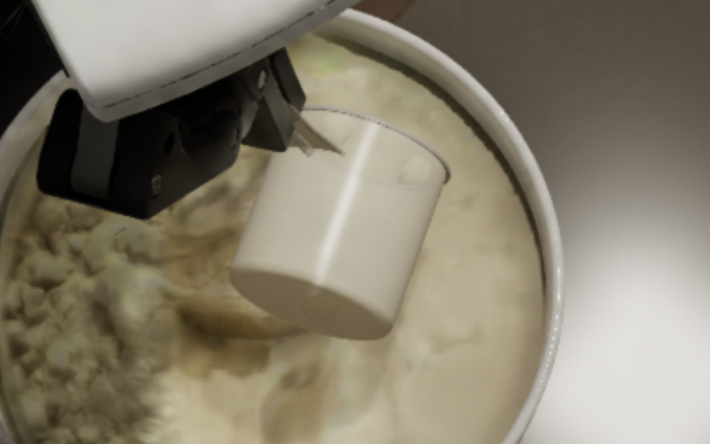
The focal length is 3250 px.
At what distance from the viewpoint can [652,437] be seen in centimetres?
92.9

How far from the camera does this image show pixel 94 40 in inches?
23.78

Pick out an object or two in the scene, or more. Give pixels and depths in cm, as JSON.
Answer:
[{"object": "scoop", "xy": [303, 258], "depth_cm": 82.2}, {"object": "white bowl", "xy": [555, 304], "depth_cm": 86.8}]

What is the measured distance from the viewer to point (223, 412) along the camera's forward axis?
0.885 meters

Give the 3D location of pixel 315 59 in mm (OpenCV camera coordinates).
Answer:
(-11, -45, 904)

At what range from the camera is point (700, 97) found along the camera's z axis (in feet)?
3.157

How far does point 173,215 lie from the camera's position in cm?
88.0

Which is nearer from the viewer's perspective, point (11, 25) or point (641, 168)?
point (11, 25)

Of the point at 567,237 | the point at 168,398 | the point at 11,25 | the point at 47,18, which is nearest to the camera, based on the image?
the point at 47,18

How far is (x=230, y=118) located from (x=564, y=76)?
0.222 meters

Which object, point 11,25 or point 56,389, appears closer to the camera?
point 11,25

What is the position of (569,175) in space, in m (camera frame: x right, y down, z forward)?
(0.063, -0.014, 0.954)

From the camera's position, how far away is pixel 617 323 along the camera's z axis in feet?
3.084

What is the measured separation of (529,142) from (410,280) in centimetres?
9.1

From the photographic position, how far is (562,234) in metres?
0.948

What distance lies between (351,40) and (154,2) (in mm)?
305

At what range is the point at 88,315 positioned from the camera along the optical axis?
0.875 meters
